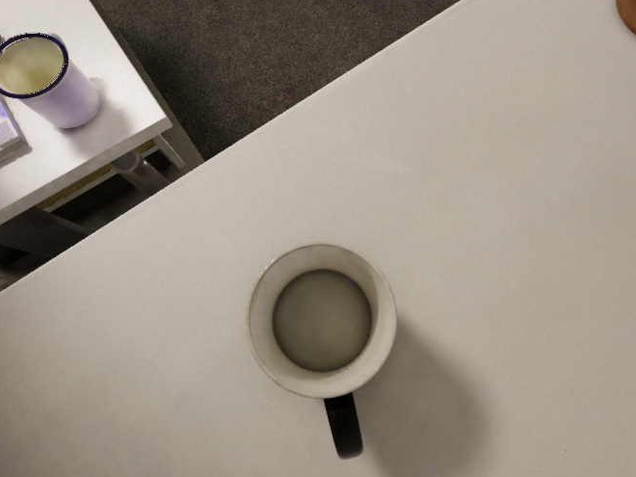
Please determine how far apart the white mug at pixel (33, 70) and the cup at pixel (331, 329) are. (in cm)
52.8 cm.
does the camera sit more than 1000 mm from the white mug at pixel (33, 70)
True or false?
False.
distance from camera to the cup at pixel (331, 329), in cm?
29.8 cm.
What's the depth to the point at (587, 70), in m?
0.360 m.
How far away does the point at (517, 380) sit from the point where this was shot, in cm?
29.9 cm.
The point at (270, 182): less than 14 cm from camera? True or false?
False.
